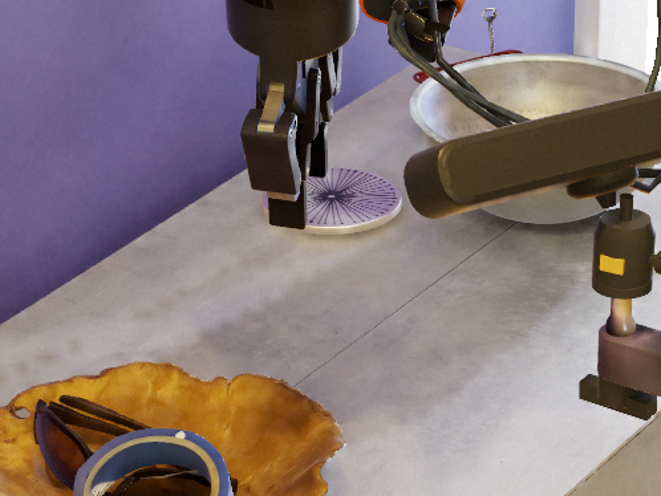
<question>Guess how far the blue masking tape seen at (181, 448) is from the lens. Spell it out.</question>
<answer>one hundred ninety-one centimetres</answer>
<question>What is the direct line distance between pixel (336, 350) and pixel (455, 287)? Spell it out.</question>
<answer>thirteen centimetres</answer>
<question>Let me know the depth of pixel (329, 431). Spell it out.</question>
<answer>one hundred ninety-six centimetres</answer>
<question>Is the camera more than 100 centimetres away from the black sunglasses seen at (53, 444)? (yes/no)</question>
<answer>yes</answer>
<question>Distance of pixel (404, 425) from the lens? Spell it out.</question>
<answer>two hundred six centimetres</answer>
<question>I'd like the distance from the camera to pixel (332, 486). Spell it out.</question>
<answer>one hundred ninety-nine centimetres</answer>
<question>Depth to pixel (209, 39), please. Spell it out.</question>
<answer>two hundred thirty-nine centimetres</answer>
